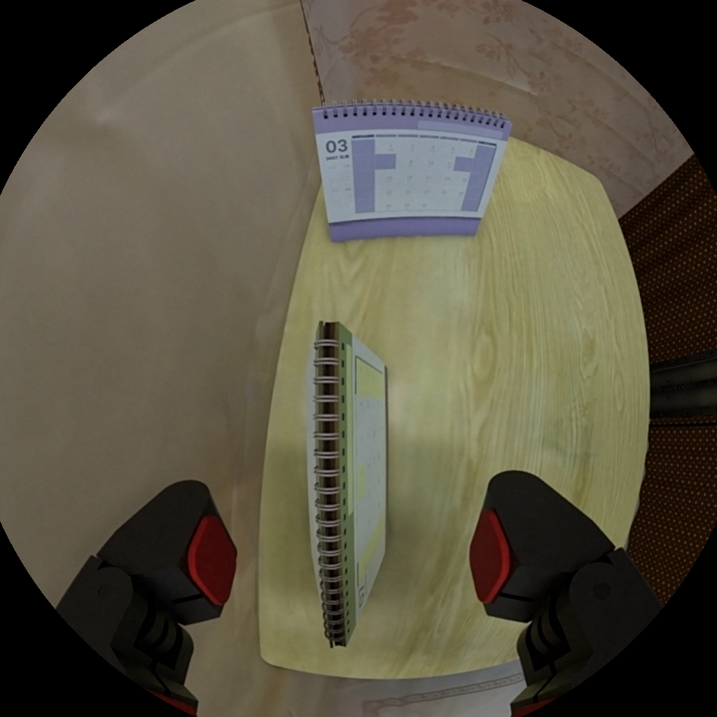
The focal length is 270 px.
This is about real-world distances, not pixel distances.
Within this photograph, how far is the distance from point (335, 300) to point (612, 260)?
1.648ft

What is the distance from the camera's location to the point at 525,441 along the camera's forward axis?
270 mm

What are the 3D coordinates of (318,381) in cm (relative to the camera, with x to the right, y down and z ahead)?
(-1.8, 1.0, 12.1)

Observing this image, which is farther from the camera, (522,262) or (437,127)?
(522,262)

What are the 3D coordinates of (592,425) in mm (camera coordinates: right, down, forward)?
(324, 93, 270)

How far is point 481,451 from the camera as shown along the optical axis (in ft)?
0.89

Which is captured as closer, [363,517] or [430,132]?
[363,517]

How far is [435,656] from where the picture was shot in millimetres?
211

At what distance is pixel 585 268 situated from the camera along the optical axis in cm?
31.1

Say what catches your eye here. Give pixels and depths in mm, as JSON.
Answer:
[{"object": "purple desk calendar", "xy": [452, 159], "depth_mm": 212}]

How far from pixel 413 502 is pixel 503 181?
49.1 cm

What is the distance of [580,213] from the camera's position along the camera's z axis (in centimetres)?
33.2

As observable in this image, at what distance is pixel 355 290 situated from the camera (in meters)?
0.30

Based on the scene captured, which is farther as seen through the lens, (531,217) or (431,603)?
(531,217)

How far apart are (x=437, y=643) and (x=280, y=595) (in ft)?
0.77

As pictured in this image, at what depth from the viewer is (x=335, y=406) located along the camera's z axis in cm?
12.1

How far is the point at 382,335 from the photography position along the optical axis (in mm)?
293

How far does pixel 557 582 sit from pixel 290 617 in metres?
0.36
